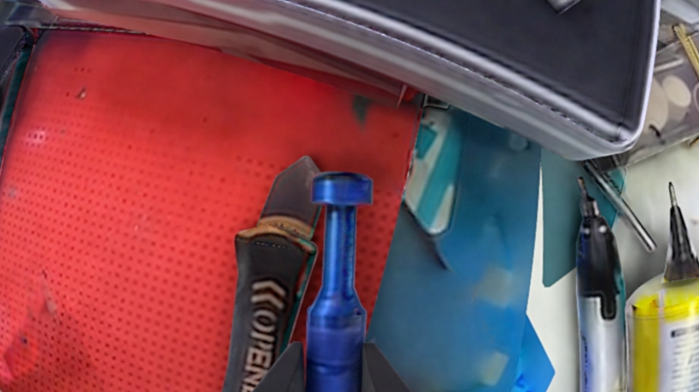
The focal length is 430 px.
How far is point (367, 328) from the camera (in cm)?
13.6
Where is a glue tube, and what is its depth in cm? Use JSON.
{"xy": [675, 370], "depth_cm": 9.6}
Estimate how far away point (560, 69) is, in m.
0.085
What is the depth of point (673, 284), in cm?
10.8
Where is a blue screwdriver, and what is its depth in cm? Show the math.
Location: (325, 328)
Edge pixels: (305, 356), (362, 358)
Span in pixels = √((362 - 305)² + (358 - 356)²) = 57 px
Real span ≈ 1.5 cm
Depth = focal length × real span / span in pixels = 430 × 1.5 / 57 = 11.3 cm
